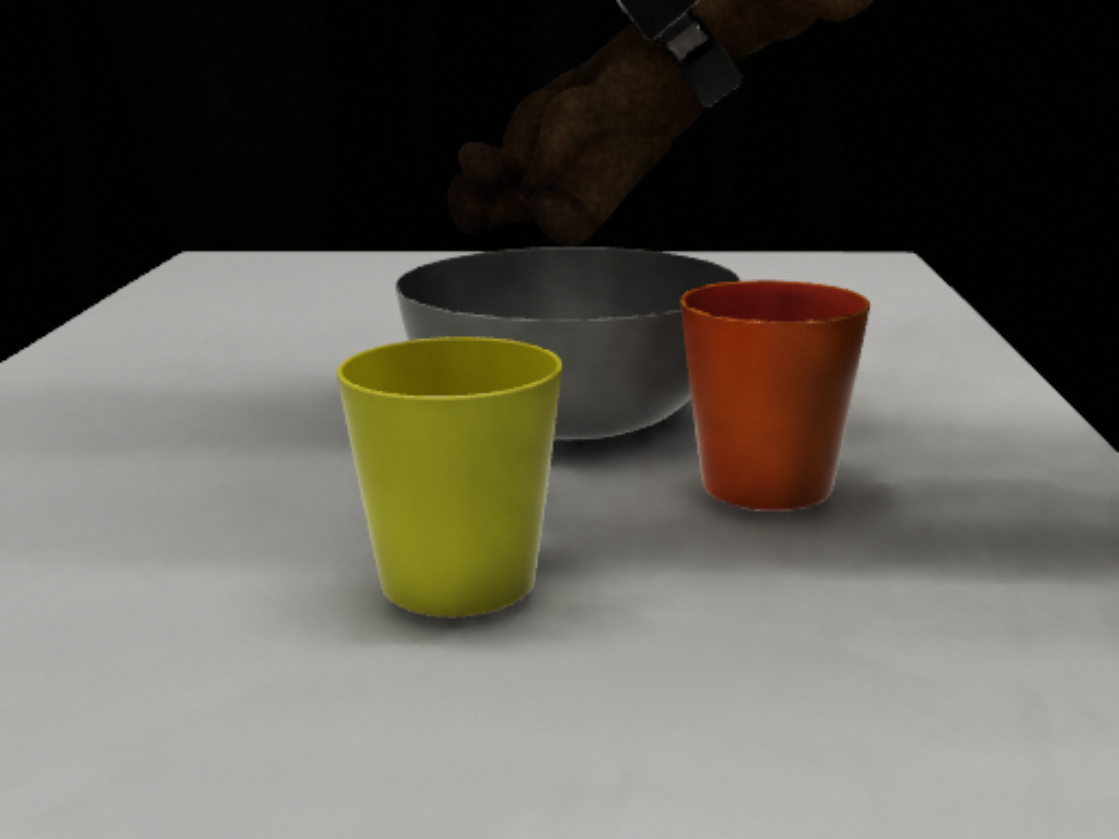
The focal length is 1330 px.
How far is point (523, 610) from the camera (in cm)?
46.6
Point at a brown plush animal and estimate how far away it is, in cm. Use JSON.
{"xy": [630, 84], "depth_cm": 59.8}
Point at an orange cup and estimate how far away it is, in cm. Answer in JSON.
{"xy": [761, 438], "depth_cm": 53.1}
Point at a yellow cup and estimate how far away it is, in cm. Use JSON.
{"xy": [420, 427], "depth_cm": 42.4}
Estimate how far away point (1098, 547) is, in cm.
51.2
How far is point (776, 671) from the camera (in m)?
0.422
